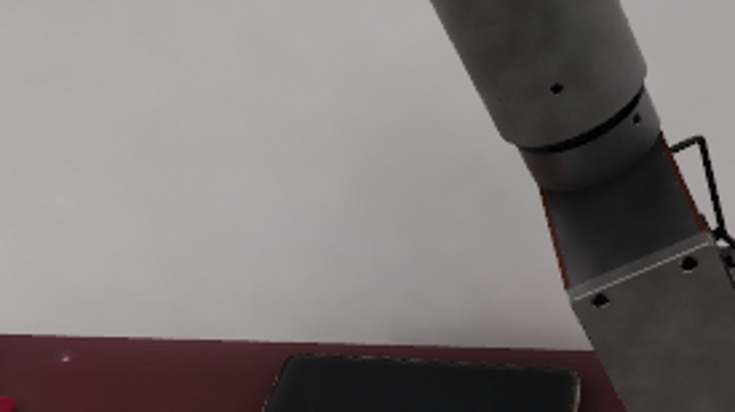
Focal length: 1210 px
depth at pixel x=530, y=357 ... 68.7cm
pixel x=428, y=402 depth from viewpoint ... 64.6cm
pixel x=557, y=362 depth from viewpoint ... 68.0cm
